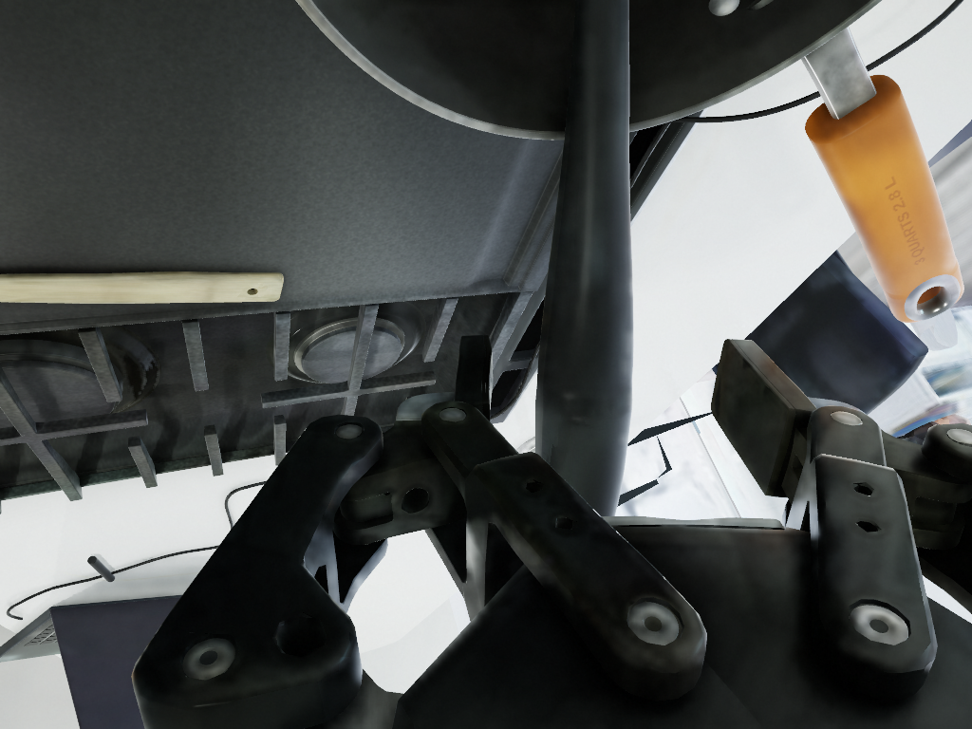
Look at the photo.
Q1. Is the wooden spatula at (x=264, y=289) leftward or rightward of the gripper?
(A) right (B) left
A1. B

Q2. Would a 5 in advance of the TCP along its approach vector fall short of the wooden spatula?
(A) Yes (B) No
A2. A

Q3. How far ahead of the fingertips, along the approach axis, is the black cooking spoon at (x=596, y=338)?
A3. 0.8 in

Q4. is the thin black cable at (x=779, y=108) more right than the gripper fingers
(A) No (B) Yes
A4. B

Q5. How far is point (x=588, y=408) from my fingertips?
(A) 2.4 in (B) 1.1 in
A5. B

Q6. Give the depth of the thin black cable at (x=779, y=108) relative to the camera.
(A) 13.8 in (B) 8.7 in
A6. A

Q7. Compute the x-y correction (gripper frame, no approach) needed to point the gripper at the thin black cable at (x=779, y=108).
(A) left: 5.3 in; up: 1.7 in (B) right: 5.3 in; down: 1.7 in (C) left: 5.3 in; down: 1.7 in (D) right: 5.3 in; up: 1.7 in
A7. D

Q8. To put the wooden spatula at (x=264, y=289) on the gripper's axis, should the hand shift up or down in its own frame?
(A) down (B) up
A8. A

